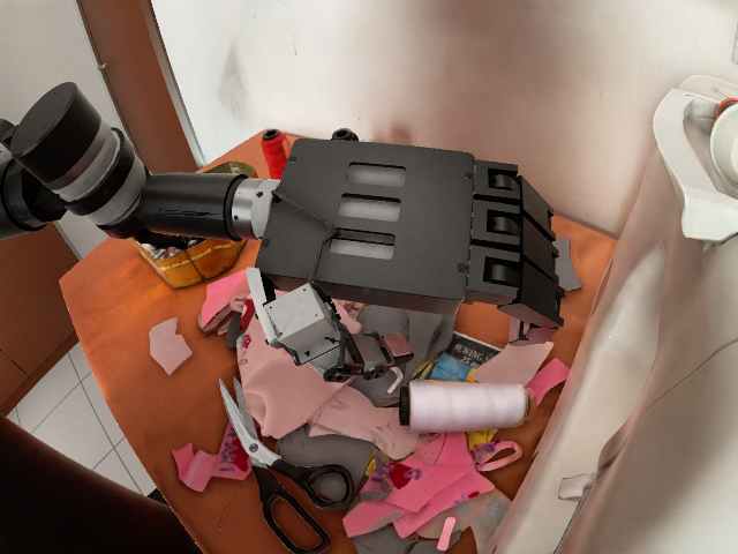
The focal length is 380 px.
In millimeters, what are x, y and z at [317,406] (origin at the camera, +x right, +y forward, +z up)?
(-48, 335, -120)

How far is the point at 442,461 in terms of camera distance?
285mm

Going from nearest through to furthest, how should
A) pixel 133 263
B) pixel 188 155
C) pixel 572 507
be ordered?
pixel 572 507 → pixel 133 263 → pixel 188 155

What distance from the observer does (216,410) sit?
358 millimetres

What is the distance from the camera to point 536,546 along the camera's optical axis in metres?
0.174

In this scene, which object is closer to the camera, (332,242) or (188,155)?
(332,242)

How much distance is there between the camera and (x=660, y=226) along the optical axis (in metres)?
0.186

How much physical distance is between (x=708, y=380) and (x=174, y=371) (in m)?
0.466

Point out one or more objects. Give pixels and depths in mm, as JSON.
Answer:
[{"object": "large white thread spool", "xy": [434, 405], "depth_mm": 294}, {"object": "black handled scissors", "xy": [250, 441], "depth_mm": 322}]

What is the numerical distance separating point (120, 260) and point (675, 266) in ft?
2.386

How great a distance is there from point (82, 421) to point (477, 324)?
1645 millimetres

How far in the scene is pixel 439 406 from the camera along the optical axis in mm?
293

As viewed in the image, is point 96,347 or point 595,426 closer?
point 595,426

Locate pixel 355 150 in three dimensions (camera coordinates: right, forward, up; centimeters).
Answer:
(-0.9, 25.4, 8.8)

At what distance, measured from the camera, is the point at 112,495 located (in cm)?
25.3

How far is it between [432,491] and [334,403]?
12.1 cm

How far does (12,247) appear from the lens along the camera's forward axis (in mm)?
1083

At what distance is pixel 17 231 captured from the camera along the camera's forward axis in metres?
0.239
